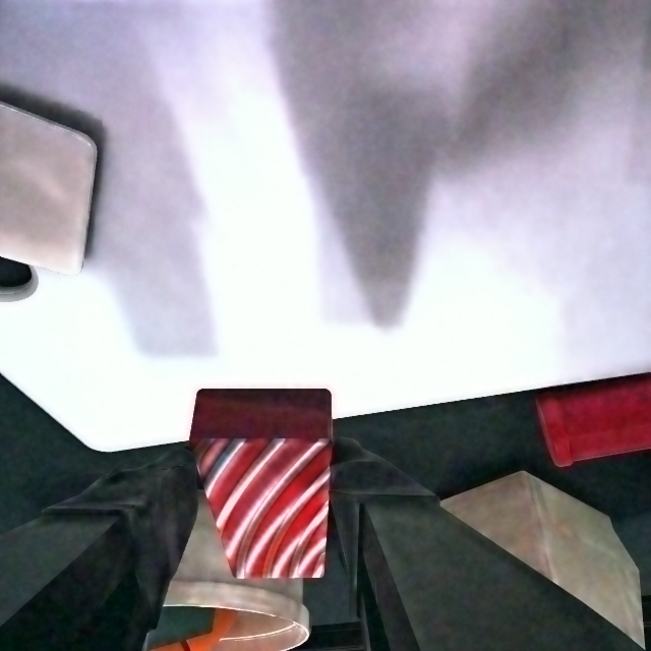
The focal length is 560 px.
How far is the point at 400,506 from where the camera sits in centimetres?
7.7

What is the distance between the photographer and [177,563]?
0.326ft

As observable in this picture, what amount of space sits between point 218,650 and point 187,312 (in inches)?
9.76

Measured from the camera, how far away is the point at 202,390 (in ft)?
0.33

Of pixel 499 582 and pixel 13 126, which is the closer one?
pixel 499 582

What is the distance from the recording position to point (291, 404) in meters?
0.10

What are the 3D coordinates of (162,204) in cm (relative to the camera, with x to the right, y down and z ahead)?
(-4.2, -3.1, 14.4)

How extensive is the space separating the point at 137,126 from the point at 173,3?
2.9cm

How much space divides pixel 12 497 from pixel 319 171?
0.26m

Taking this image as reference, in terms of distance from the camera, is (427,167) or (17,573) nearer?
(17,573)

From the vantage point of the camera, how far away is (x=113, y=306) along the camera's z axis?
17.3cm

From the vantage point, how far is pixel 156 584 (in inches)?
3.50

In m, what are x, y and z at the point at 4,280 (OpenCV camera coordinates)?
(-0.099, -0.014, 0.173)

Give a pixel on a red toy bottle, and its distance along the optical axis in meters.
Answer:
[604, 428], 0.200 meters

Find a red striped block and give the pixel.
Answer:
(258, 471)

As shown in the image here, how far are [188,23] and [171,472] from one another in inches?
3.40

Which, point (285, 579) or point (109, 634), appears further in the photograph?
point (285, 579)

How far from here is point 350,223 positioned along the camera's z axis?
0.490ft

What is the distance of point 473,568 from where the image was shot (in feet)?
0.20
